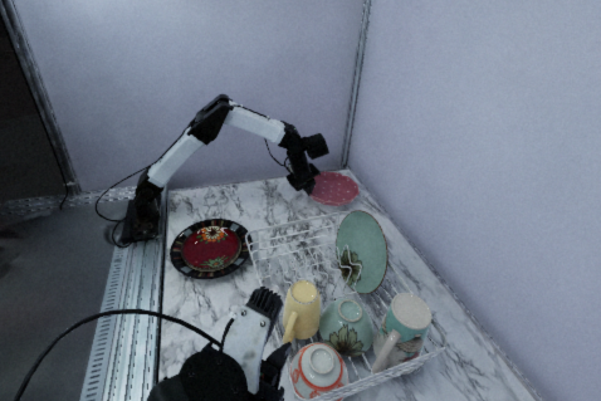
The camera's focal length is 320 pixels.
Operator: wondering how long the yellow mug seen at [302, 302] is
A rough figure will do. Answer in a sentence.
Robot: The longest measurement of the yellow mug seen at [302, 302] is around 12 cm.
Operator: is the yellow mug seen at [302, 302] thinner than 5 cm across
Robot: no
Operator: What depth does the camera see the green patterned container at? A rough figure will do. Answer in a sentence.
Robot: Looking through the camera, the green patterned container is about 65 cm away.
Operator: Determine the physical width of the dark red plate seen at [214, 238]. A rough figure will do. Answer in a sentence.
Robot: Edge to edge, the dark red plate seen at [214, 238] spans about 16 cm.
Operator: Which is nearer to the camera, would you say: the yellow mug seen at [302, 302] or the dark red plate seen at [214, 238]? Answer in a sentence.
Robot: In the comparison between the yellow mug seen at [302, 302] and the dark red plate seen at [214, 238], the closer to the camera is the yellow mug.
